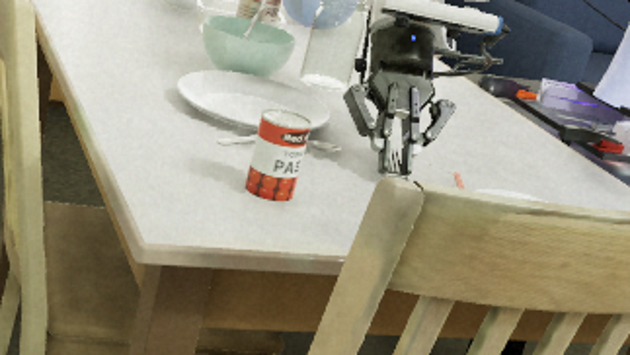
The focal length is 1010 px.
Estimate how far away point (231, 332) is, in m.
1.402
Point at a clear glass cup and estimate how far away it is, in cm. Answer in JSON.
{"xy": [348, 22], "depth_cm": 147.7}
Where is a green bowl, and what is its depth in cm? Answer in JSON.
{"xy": [225, 45], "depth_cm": 142.5}
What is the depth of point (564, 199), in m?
1.265
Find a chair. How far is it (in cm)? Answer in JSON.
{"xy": [78, 316], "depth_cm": 136.1}
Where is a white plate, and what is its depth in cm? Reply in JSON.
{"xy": [244, 102], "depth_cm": 136.9}
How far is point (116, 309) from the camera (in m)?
1.399
